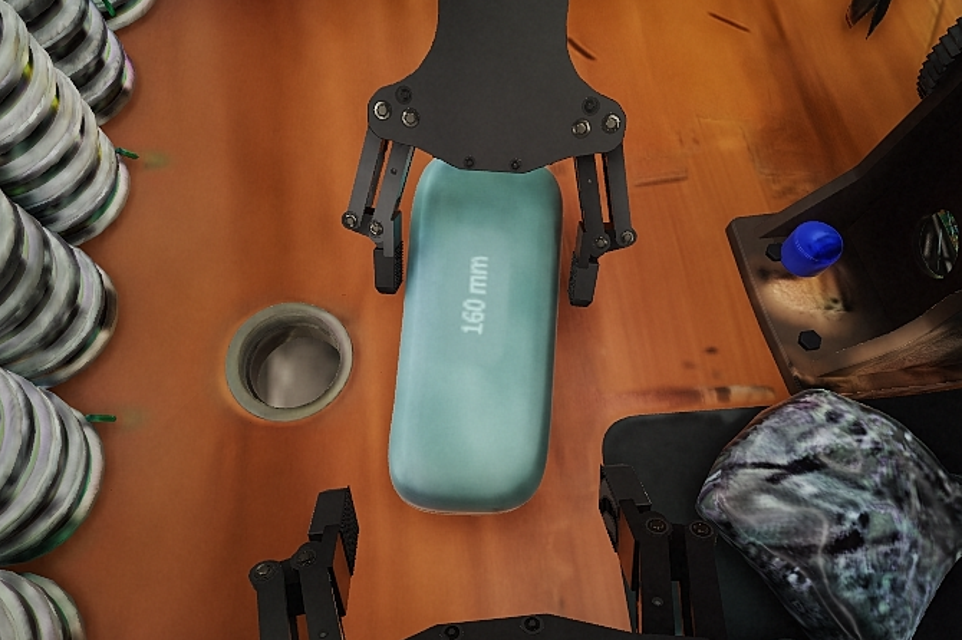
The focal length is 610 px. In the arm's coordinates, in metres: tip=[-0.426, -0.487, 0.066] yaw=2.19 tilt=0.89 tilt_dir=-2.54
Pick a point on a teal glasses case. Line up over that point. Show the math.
Teal glasses case: pixel (445, 402)
Spot straight below the gripper: (473, 511)
Error right in the picture ~ -0.007 m
Error up in the picture ~ 0.038 m
Picture right, in the arm's axes = (cos(yaw), sin(yaw)) = (cos(2.19), sin(2.19)) = (-0.580, 0.814)
Picture up, in the arm's axes = (-sin(yaw), cos(yaw)) = (-0.814, -0.580)
Move = error right * picture right + error up * picture up = -0.007 * (-0.580, 0.814) + 0.038 * (-0.814, -0.580) = (-0.027, -0.028) m
Goal = tip + move = (-0.426, -0.487) + (-0.027, -0.028) = (-0.453, -0.515) m
Distance to move = sqrt((-0.027)**2 + (-0.028)**2) = 0.039 m
Lined up before moving (within 0.02 m)? 0.039 >= 0.02, so no
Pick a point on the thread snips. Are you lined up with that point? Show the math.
Thread snips: pixel (863, 3)
Spot straight below the gripper: (473, 511)
Error right in the picture ~ 0.246 m
Error up in the picture ~ 0.264 m
Picture right, in the arm's axes = (cos(yaw), sin(yaw)) = (cos(2.19), sin(2.19)) = (-0.580, 0.814)
Picture up, in the arm's axes = (-sin(yaw), cos(yaw)) = (-0.814, -0.580)
Move = error right * picture right + error up * picture up = 0.246 * (-0.580, 0.814) + 0.264 * (-0.814, -0.580) = (-0.358, 0.047) m
Goal = tip + move = (-0.426, -0.487) + (-0.358, 0.047) = (-0.784, -0.440) m
Distance to move = sqrt((-0.358)**2 + 0.047**2) = 0.361 m
Lined up (within 0.02 m)? 0.361 >= 0.02, so no
